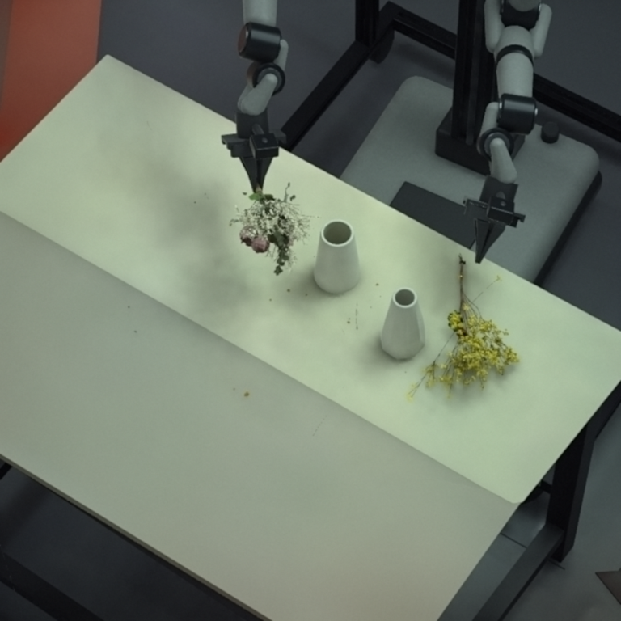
How far is the white vase at <410, 337> from where the picture was taken?
A: 12 feet
B: 3 feet
C: 6 feet
D: 25 feet
Answer:
A
How far away from the viewer does the yellow flower bouquet at <453, 322> sit?
A: 6 feet
B: 12 feet
Answer:
B
Verify: point <361, 42> has smaller depth from the camera than the white flower bouquet at <247, 236>.
A: Yes
B: No
Answer:
B
What's the depth to point <257, 217>?
A: 19 feet
B: 12 feet
C: 7 feet
D: 31 feet
Answer:
B
Who's farther from the camera here, point <488, 568> or point <322, 374>?
A: point <322, 374>
B: point <488, 568>
Answer:
B
Which has the lower depth value, point <263, 494> or point <589, 181>?
A: point <263, 494>
B: point <589, 181>
Answer:
A
How far is point <588, 105> from me, looking through this camera?
A: 15 feet
B: 27 feet
Answer:
A
